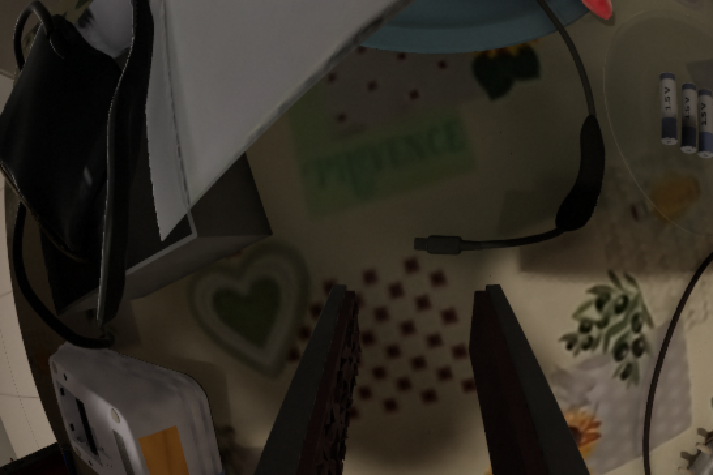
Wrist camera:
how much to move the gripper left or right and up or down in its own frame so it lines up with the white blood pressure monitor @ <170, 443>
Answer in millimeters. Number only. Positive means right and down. -133, 113
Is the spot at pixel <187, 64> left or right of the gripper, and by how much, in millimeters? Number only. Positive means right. -66
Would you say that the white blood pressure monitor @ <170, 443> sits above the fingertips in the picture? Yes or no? No.
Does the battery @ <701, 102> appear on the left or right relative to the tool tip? right
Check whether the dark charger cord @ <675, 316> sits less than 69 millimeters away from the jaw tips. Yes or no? No.
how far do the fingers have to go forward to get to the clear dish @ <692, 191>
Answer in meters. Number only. 0.084
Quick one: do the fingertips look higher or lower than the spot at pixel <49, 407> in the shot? Higher.
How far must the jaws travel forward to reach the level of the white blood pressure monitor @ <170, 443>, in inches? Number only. 0.7
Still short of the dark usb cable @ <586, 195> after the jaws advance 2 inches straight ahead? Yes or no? Yes.
